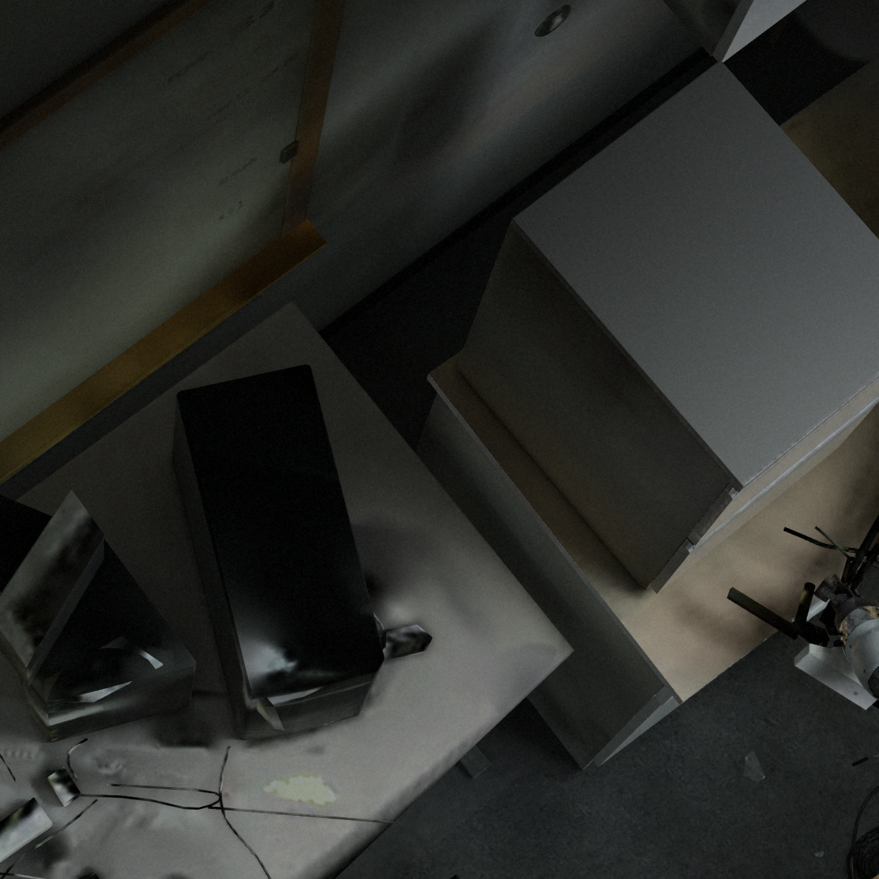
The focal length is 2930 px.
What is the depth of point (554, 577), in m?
4.710
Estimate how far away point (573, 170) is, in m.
5.647
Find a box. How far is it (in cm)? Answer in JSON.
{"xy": [63, 566], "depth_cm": 410.3}
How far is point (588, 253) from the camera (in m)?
3.924
